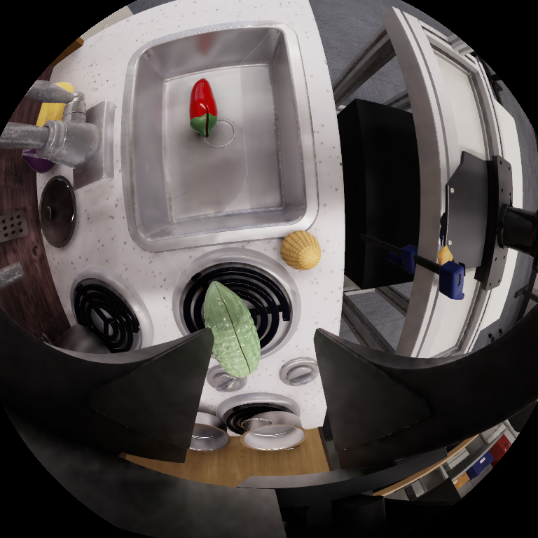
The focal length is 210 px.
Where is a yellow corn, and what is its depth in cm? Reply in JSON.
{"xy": [306, 249], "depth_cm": 15.2}
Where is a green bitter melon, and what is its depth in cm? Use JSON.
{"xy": [232, 333], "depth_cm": 14.8}
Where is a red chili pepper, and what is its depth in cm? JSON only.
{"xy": [204, 108], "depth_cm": 16.2}
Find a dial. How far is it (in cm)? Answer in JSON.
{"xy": [307, 372], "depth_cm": 22.6}
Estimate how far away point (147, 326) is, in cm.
19.3
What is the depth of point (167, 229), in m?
0.203
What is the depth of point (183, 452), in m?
0.062
